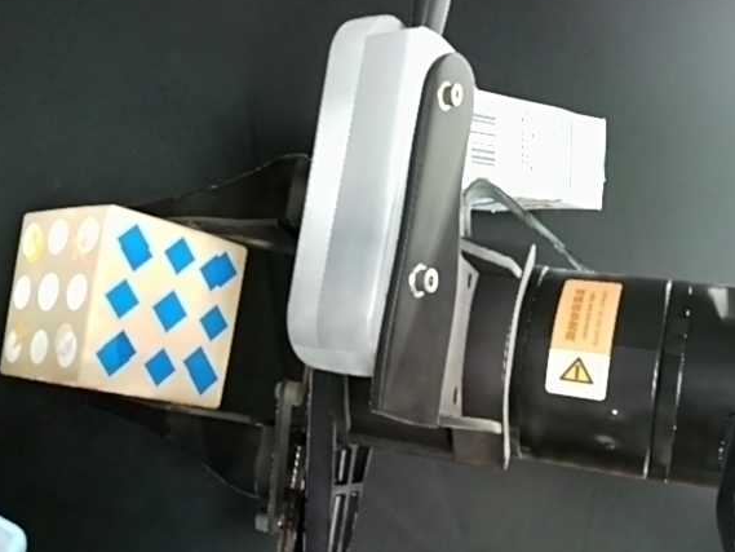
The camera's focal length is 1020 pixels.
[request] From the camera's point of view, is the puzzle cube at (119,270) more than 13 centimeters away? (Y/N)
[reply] Y
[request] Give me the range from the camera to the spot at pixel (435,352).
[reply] 24.2 centimeters
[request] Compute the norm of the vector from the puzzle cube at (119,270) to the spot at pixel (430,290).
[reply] 11.8 centimeters
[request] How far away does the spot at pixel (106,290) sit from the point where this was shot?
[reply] 30.5 centimeters
